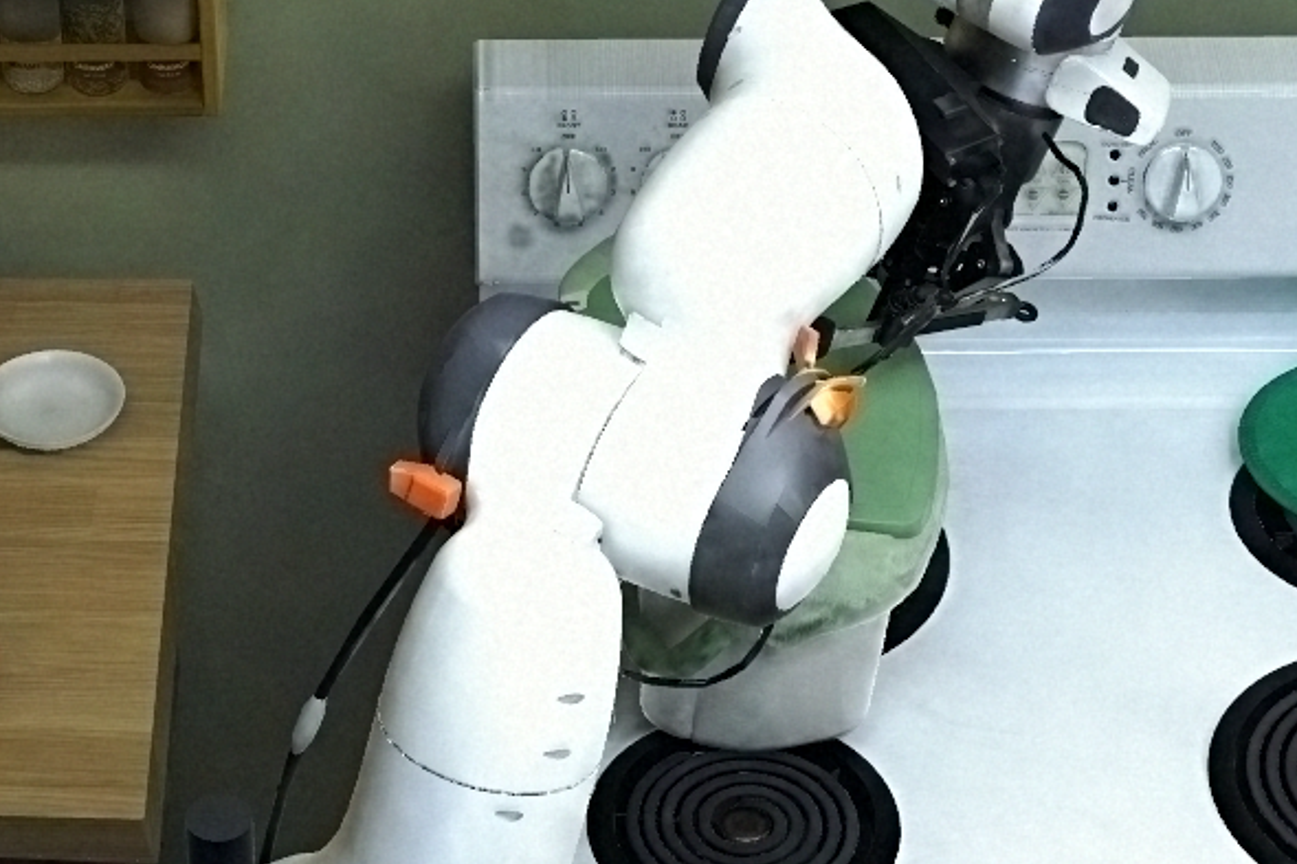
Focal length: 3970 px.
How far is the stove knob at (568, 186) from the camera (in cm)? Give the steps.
Real span ≈ 5.1 cm
Edge pixels: (568, 147), (568, 224)
Span in pixels = 224 - 147 = 77 px
Distance = focal length · real span / span in pixels = 3970 · 5.1 / 77 = 262.9 cm
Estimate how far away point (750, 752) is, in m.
2.456
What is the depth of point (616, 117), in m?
2.607
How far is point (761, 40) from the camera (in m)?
1.953
